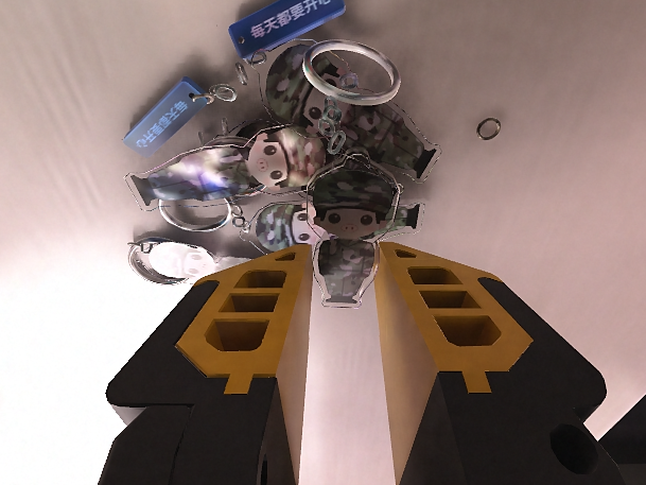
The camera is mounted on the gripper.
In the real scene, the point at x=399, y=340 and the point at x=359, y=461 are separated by 25.0 cm, point to point.
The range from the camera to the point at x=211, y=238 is 14.6 cm.
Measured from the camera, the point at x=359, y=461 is 29.3 cm away.
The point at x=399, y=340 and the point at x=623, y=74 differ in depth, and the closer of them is the point at x=399, y=340.
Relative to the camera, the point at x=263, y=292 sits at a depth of 8.6 cm.
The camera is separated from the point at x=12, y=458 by 26.9 cm.
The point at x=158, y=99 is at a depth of 11.0 cm.
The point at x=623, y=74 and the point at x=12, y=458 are 39.4 cm apart.
